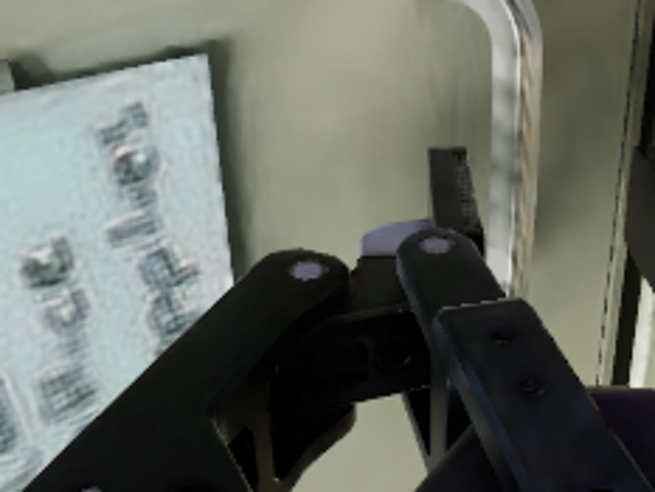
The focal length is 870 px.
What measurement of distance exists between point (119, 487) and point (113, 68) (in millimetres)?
84

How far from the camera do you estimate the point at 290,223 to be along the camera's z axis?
18.8cm

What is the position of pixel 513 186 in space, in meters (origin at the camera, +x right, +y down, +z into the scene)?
(0.040, -0.013, 0.186)

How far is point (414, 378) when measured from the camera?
0.13 meters

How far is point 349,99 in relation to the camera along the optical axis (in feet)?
0.61

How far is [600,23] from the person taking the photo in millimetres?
240

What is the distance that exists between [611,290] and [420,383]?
19.4 centimetres

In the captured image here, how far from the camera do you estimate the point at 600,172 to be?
0.879ft

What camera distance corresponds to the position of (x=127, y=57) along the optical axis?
0.15 m

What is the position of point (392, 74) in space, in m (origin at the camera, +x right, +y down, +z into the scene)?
(0.015, -0.039, 0.192)

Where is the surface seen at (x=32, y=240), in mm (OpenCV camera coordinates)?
(-48, -1, 146)

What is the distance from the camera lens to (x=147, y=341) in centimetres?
16.7

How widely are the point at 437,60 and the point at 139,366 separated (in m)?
0.10

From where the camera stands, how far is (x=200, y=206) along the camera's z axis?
0.530ft

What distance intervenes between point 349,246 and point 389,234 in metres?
0.06

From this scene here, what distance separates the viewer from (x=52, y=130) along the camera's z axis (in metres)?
0.14

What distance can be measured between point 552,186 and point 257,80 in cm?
11.7

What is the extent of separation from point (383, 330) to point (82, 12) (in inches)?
2.81
